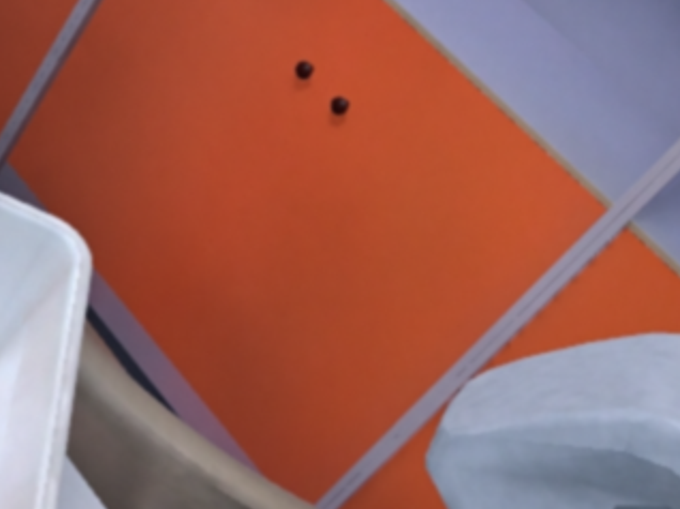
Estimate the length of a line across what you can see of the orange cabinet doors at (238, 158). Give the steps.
Real span: about 76.5 cm
Opposite edges: (89, 19), (455, 361)
Span in pixels = sqrt((455 - 89)^2 + (361 - 19)^2) = 501 px
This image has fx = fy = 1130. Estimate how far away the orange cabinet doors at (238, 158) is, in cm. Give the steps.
Distance from the camera = focal length * real span / span in pixels = 1130 * 76.5 / 501 = 172.5 cm
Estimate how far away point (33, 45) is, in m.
1.900
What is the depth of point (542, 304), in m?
1.403
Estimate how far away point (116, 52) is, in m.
1.792
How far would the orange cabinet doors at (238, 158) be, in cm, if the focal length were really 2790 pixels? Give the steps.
Distance from the camera = focal length * real span / span in pixels = 2790 * 76.5 / 501 = 426.0 cm
